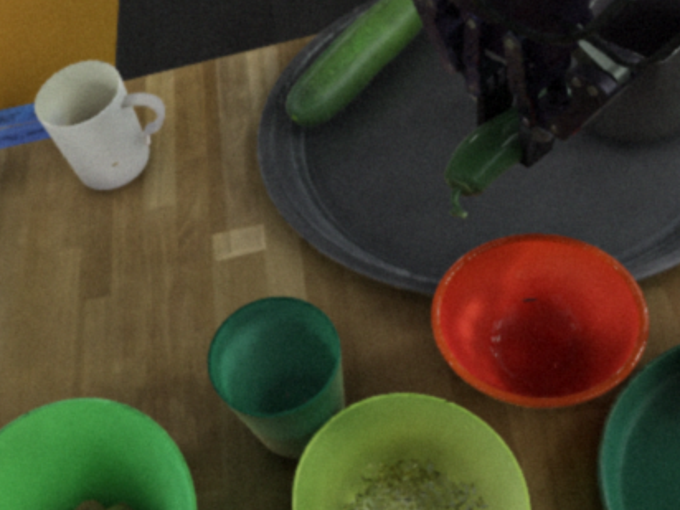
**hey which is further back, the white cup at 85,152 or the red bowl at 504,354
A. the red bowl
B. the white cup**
B. the white cup

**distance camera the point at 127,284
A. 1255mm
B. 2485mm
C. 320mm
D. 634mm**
D. 634mm

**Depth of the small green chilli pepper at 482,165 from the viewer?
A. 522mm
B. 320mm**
A. 522mm

